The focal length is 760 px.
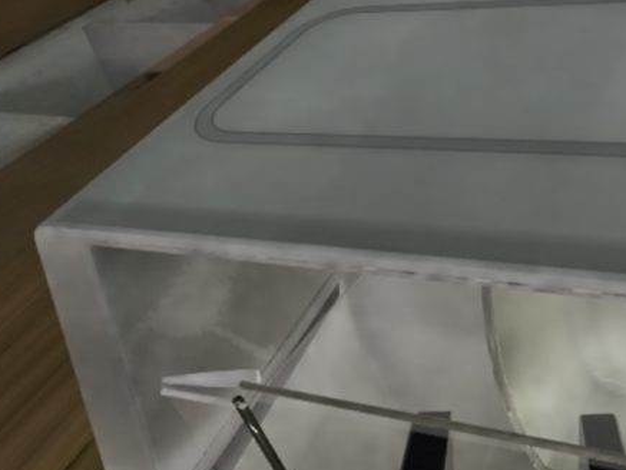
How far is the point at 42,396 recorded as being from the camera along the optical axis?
632mm

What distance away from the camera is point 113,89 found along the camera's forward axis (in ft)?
4.90

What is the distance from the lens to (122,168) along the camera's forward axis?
5.10 inches

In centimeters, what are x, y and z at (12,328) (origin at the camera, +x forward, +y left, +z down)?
(71.0, 23.0, 7.1)

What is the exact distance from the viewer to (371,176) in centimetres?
10.4

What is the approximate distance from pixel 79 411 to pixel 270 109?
0.52 m

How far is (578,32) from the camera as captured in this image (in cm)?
11.8

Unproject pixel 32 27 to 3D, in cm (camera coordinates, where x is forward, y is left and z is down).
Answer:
(133.1, 42.8, -33.7)

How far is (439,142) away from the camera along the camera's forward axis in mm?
105

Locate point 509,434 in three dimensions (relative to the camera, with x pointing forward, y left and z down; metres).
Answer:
(0.098, -0.026, 0.026)

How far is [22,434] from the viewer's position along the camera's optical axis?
60.6cm

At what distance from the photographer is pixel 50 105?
55.28 inches

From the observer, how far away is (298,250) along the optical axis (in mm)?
97
